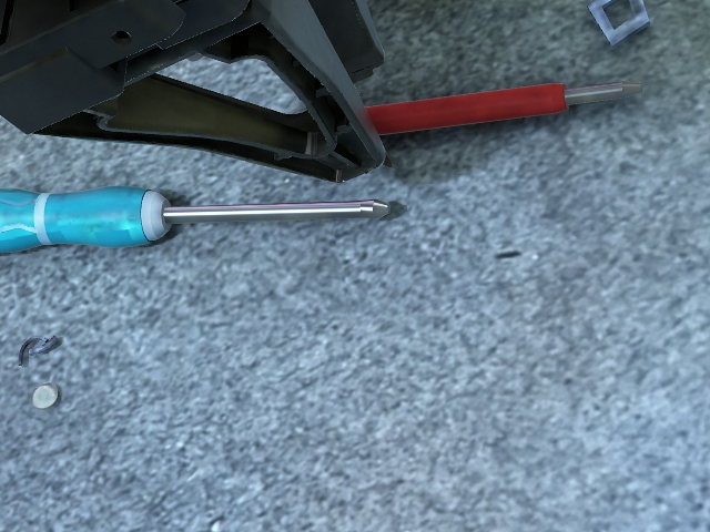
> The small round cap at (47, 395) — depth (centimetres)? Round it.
I'd estimate 56 cm.
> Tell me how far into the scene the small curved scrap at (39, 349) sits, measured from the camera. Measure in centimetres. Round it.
The depth is 57 cm.
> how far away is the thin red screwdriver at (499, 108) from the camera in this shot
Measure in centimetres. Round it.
The depth is 56 cm.
